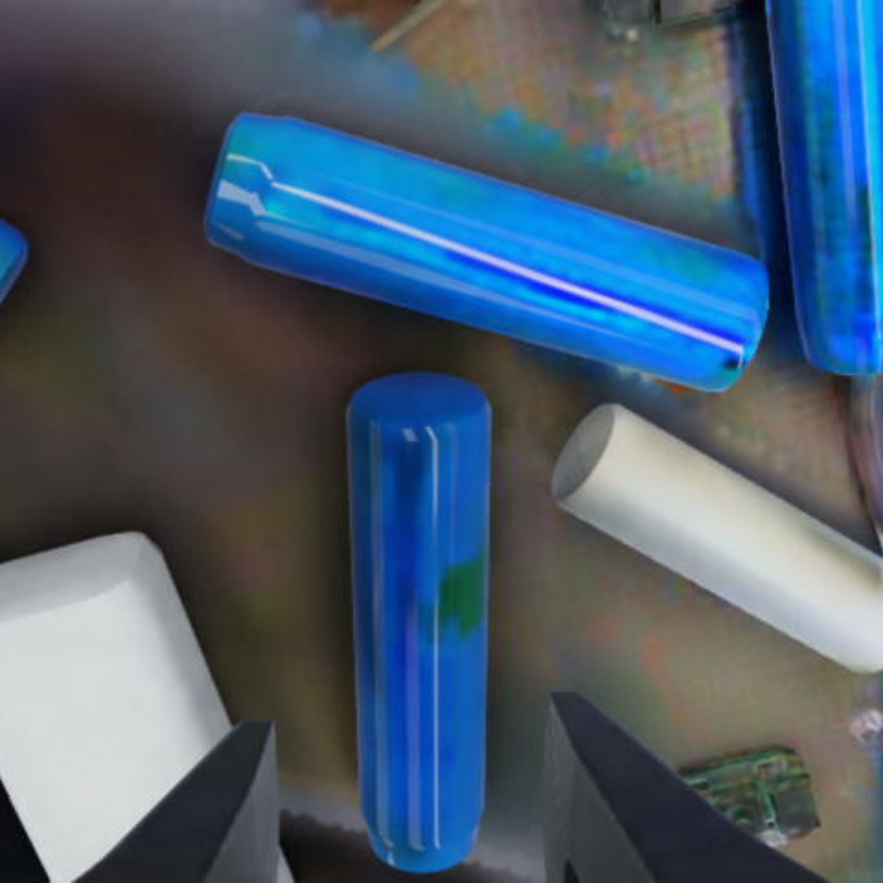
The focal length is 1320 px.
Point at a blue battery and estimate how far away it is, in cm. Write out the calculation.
Position in the image: (411, 756)
Edge pixels: (353, 621), (487, 621)
Apparent size = 487 − 353 = 134 px
Physical size ≈ 1.4 cm
Distance from the camera = focal length × physical size / apparent size = 1320 × 1.4 / 134 = 13.8 cm
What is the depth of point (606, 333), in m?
0.121
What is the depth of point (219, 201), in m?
0.116
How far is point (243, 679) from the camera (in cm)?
15.4
